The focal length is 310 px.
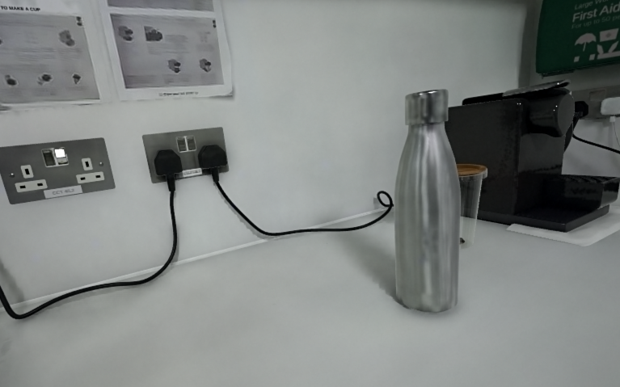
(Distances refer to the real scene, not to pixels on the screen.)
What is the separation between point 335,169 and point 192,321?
47.2 cm

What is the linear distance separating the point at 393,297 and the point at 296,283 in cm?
14.1

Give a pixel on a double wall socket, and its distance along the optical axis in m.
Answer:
(93, 168), 0.479 m

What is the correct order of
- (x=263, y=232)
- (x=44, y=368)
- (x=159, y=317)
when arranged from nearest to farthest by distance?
(x=44, y=368) → (x=159, y=317) → (x=263, y=232)

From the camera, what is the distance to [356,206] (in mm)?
791

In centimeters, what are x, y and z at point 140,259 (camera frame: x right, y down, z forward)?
(-31.7, 12.4, 53.5)

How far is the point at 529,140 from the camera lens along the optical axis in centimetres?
63.3

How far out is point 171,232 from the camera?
22.04 inches

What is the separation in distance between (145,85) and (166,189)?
0.596ft

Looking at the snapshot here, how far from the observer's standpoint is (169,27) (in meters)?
0.517

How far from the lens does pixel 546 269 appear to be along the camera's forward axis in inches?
18.43

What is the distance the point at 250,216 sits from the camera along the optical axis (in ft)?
2.106

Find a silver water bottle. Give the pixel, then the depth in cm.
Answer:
[432,229], 35.0 cm

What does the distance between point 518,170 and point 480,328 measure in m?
0.394

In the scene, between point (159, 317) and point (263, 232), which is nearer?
point (159, 317)

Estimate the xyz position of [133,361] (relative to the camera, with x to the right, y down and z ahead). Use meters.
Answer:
(-0.195, 0.185, 0.312)

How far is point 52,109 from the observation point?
17.52 inches

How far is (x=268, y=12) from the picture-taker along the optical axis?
0.613m

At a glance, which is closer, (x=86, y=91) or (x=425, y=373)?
(x=425, y=373)
